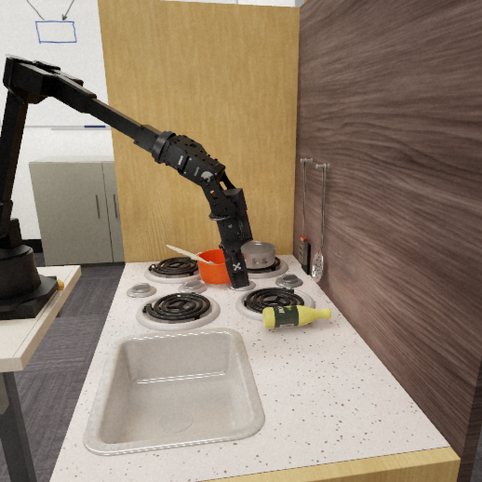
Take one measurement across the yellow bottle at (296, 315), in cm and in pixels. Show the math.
True span ≈ 10.9 cm
Endpoints: (262, 318), (331, 313)
Span in pixels = √((331 - 262)² + (318 - 313)²) = 69 px
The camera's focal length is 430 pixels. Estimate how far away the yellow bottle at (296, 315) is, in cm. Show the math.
Distance from the camera = focal length · true span / span in pixels = 430 · 10.9 / 69 = 67.9 cm
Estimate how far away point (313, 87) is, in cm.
81.1
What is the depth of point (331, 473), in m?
0.403
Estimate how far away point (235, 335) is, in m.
0.648
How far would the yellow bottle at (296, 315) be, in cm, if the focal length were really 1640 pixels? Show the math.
Distance from the camera = focal length · true span / span in pixels = 1640 · 10.9 / 69 = 259.1 cm
